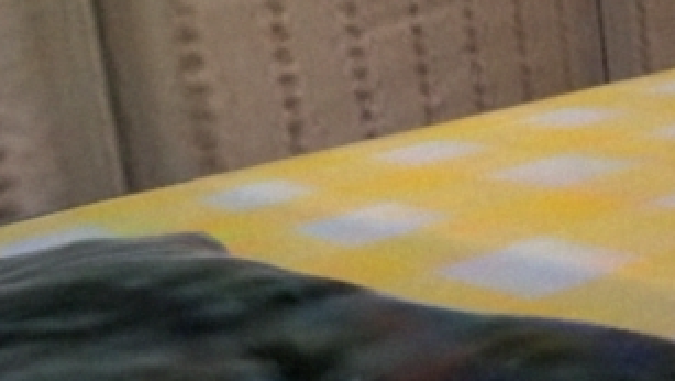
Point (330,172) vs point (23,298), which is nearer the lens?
point (23,298)
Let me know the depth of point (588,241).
approx. 20.6 centimeters
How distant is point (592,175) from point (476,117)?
approx. 10.9 centimeters
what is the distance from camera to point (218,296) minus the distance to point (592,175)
approx. -10.7 centimeters
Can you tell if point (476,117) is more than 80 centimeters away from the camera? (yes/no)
no
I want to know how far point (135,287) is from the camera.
approx. 15.4 centimeters
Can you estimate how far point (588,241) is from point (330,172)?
approx. 11.1 centimeters
